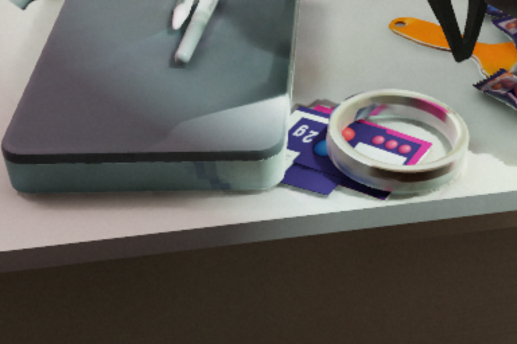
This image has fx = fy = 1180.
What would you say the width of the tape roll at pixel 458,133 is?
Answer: It's about 90 millimeters across.
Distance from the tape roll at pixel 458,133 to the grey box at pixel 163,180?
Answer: Somewhere around 191 millimeters.
